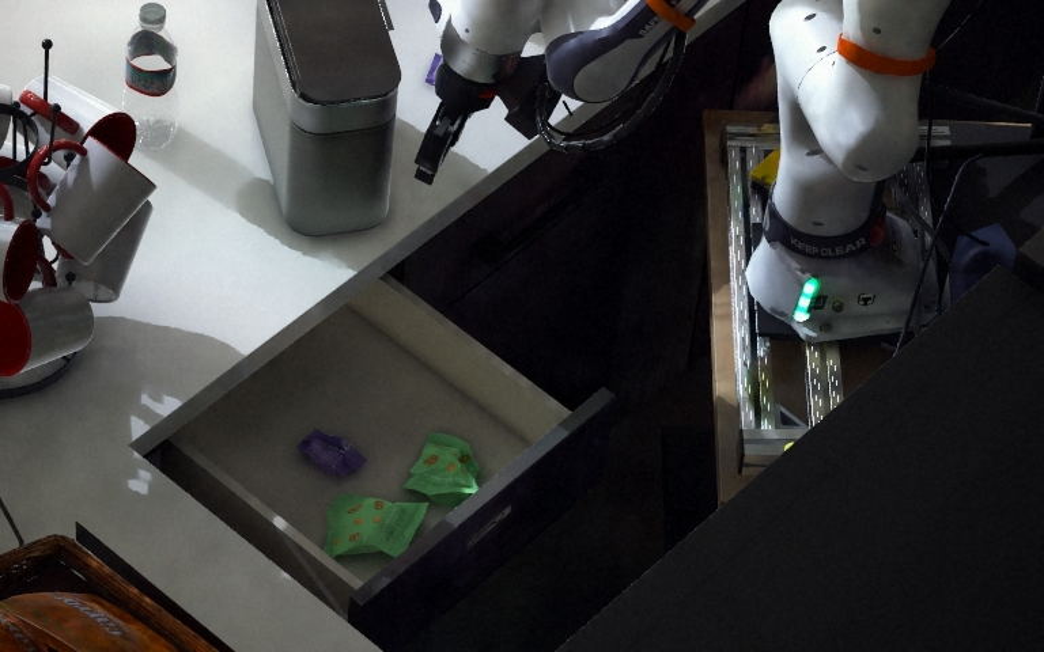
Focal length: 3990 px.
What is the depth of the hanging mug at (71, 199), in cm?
410.2
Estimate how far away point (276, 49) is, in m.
4.411
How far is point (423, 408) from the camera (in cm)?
457.2
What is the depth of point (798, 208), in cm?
448.4
